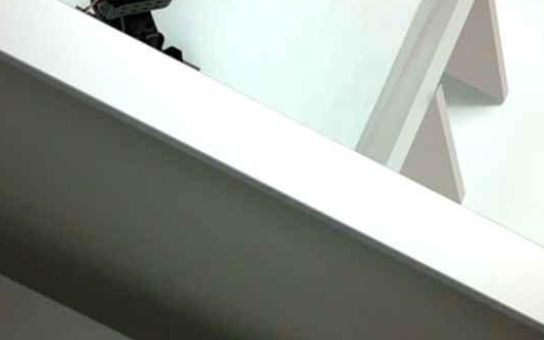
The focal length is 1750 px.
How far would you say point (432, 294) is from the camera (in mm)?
967

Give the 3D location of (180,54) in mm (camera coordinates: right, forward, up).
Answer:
(-65, 1252, 82)

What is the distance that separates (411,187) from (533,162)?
0.42 m

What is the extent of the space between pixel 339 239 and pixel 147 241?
0.656 feet

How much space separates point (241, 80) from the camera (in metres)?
1.28

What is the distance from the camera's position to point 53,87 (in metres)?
0.91

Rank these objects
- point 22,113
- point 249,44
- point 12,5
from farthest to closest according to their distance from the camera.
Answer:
point 249,44, point 22,113, point 12,5

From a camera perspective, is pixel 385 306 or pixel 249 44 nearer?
pixel 385 306

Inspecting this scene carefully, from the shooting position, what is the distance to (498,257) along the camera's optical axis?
933 mm

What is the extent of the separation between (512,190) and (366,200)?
418 mm

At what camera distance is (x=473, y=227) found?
0.93 meters

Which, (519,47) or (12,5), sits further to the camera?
(519,47)

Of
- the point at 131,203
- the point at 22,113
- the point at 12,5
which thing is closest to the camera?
the point at 12,5

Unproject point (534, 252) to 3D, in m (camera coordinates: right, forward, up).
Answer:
(0.140, 0.939, -0.044)

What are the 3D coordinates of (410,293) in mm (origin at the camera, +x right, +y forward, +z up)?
(78, 982, -69)

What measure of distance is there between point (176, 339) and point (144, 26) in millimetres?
263

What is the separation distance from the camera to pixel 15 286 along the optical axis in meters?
1.21

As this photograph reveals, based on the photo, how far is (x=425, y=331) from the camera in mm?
1037

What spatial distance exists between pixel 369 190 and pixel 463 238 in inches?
2.22

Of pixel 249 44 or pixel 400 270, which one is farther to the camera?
pixel 249 44

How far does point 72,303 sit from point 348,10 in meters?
0.31

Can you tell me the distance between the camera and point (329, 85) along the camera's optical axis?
51.22 inches

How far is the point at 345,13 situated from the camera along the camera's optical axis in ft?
4.32
